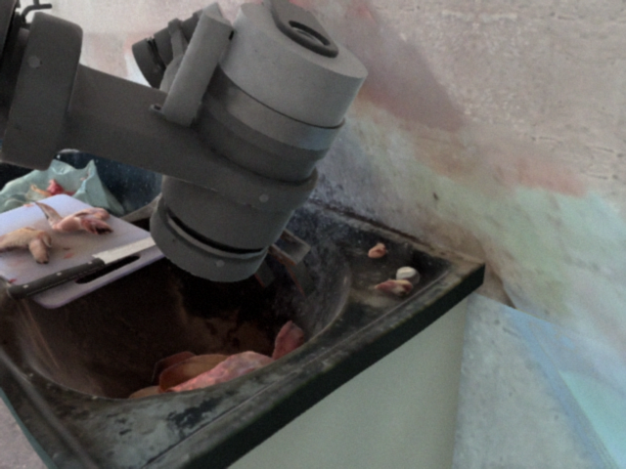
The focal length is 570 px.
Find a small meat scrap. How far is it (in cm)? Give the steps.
Pixel: (396, 285)
Endpoints: (374, 288), (412, 288)
Span in pixels = 412 - 374 = 38 px
Physical span ~ 4.6 cm
Depth = focal length * physical span / span in pixels = 570 * 4.6 / 38 = 69.0 cm
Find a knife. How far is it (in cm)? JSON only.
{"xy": [52, 282], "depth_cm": 73.7}
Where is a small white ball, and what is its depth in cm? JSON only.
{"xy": [411, 275], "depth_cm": 72.2}
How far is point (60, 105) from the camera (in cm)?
24.8
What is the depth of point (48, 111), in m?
0.247
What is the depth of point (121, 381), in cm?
83.1
